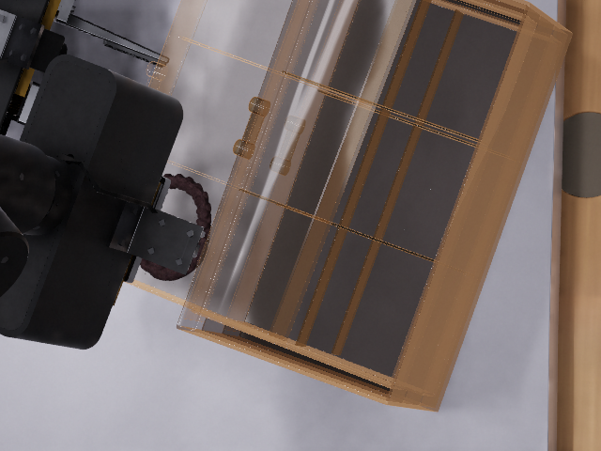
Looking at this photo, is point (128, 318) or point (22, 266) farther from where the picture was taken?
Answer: point (128, 318)
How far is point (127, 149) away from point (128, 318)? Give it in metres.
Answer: 0.26
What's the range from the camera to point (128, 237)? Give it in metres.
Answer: 1.54
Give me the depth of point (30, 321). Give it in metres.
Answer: 1.50
